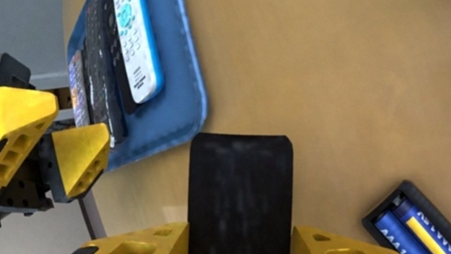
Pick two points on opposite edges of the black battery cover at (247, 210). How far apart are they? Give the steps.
Actual size ≈ 3.6 cm
Edges: (187, 209), (291, 212)
Size in pixels = √((291 − 187)² + (212 − 209)²) = 104 px
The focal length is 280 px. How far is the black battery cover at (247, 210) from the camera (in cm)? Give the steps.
Distance = focal length × actual size ÷ size in pixels = 280 × 3.6 ÷ 104 = 9.7 cm
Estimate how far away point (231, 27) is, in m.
0.180
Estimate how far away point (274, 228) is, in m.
0.095
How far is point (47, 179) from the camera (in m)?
0.188
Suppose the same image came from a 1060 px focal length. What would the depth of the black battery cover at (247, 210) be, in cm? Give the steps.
Distance = focal length × actual size ÷ size in pixels = 1060 × 3.6 ÷ 104 = 36.7 cm
